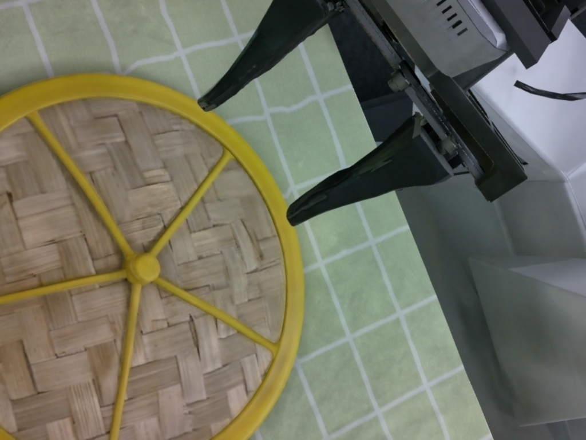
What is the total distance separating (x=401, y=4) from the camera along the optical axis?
0.354m

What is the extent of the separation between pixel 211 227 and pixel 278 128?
0.317 feet

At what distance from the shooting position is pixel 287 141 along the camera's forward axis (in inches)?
25.32

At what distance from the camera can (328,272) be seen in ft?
2.105

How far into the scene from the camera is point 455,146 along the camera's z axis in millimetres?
427

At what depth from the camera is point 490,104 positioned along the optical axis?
2.440ft

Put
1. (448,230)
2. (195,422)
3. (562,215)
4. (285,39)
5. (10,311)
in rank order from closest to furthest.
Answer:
(285,39) → (10,311) → (195,422) → (562,215) → (448,230)

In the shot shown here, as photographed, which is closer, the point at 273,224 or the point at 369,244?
the point at 273,224

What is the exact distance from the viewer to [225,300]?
57.1 cm

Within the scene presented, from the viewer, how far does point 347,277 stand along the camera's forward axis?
647mm

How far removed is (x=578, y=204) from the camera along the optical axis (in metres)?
0.831

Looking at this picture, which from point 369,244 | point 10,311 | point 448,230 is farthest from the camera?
point 448,230

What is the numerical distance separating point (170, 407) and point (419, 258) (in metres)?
0.205

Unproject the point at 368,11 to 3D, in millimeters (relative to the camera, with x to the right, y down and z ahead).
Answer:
(31, -85, 434)

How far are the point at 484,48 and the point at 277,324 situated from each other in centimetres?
28.2

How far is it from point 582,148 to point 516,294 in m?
0.126

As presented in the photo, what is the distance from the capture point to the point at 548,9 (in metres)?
0.407

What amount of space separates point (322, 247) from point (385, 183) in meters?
0.210

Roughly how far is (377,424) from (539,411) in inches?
11.21

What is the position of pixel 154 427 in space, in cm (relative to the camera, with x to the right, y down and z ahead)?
(-7.1, 10.6, 54.6)

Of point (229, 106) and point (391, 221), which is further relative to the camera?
point (391, 221)

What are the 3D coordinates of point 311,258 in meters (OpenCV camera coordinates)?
(0.011, 0.023, 0.637)

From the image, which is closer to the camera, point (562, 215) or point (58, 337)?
point (58, 337)
